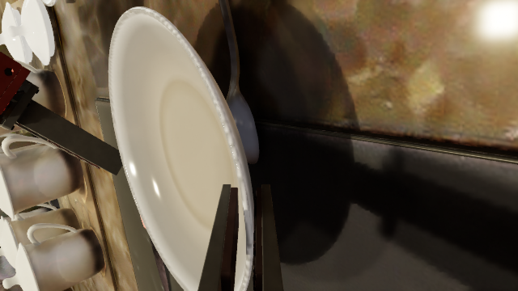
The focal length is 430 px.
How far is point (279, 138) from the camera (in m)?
0.24
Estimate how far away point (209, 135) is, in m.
0.22
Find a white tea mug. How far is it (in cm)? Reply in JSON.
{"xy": [36, 169], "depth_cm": 58.9}
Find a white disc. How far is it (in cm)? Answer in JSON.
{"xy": [38, 20], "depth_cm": 54.6}
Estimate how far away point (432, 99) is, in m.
0.17
